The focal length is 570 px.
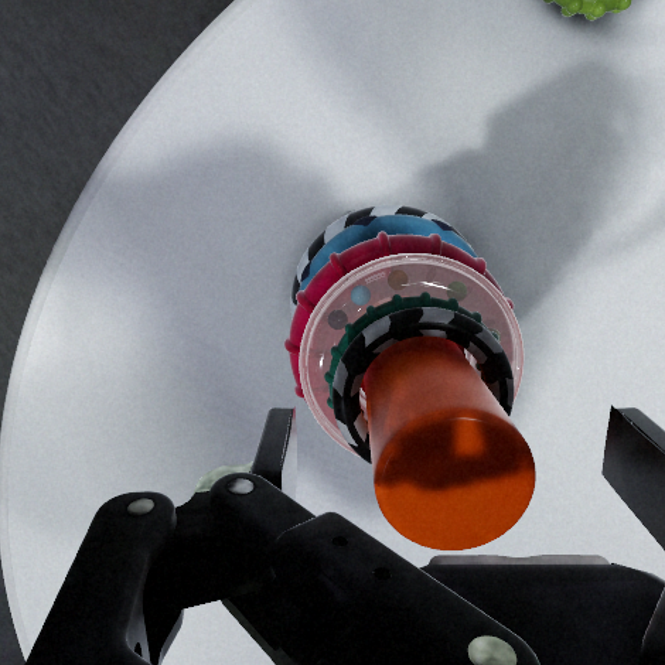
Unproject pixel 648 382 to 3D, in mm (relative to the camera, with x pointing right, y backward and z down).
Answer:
(188, -341, 30)

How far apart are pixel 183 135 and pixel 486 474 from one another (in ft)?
0.786

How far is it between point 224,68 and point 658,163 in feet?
0.762

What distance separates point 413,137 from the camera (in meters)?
0.300

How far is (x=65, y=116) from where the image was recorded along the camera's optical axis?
129.3 centimetres

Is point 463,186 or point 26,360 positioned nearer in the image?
point 463,186

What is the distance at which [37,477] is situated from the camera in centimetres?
36.0

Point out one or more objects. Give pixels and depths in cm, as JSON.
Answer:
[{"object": "ring holder", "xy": [428, 463], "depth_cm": 14.0}]

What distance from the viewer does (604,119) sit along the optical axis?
29.7cm

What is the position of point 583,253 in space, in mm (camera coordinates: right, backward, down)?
(139, -318, -44)

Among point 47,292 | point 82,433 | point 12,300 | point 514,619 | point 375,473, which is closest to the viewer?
point 514,619

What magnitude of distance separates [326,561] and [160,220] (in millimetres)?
262

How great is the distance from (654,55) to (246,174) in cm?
21.5

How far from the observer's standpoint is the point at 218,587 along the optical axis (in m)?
0.112

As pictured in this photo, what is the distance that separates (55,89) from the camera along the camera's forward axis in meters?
1.276

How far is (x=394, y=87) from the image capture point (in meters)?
0.292

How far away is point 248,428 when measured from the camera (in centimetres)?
35.0

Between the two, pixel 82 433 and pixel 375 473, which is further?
pixel 82 433
